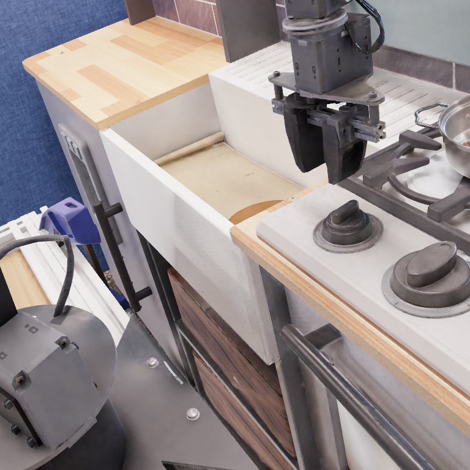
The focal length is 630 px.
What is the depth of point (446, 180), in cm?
45.9
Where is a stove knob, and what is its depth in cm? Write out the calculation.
Location: (338, 223)
Endpoints: (325, 239), (367, 214)
Span in pixels = √((367 - 325)² + (239 - 214)²) = 49 px
Real span ≈ 3.5 cm
Distance from the camera = focal length × real span / span in pixels = 630 × 3.5 / 49 = 45.0 cm
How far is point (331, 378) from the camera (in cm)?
43.1
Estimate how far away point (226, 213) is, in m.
0.703
